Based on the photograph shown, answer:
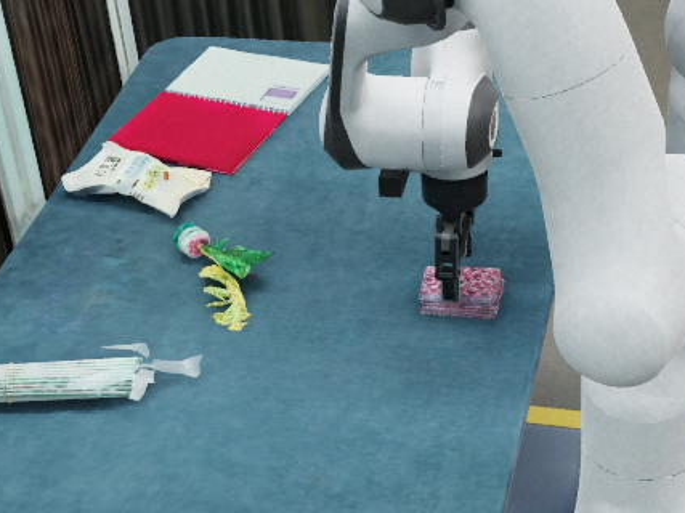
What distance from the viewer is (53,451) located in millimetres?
1744

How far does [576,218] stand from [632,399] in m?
0.20

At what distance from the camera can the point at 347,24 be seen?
1.50 m

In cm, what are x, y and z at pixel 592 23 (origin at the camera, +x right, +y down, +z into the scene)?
(18.9, -17.6, 121.5)

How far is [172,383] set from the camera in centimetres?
182.2

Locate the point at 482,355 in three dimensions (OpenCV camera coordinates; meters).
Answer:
(0.158, 0.112, 1.817)

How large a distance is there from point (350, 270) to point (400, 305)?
0.325ft

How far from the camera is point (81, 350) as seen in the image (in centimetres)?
188.9

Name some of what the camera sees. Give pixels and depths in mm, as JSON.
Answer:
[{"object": "cream snack bag", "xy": [151, 178], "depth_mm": 2119}]

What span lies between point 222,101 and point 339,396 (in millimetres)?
696

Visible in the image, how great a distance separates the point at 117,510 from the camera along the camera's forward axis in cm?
165.9

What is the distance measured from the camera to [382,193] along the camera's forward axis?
1788 mm

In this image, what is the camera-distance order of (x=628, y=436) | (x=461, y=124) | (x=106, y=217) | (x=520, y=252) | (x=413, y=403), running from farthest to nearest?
1. (x=106, y=217)
2. (x=520, y=252)
3. (x=413, y=403)
4. (x=461, y=124)
5. (x=628, y=436)

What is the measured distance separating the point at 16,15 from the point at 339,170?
1.561 feet

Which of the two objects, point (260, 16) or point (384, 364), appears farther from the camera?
point (260, 16)

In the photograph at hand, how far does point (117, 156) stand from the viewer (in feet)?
7.18

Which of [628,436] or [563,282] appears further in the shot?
[628,436]

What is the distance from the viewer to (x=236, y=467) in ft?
5.57
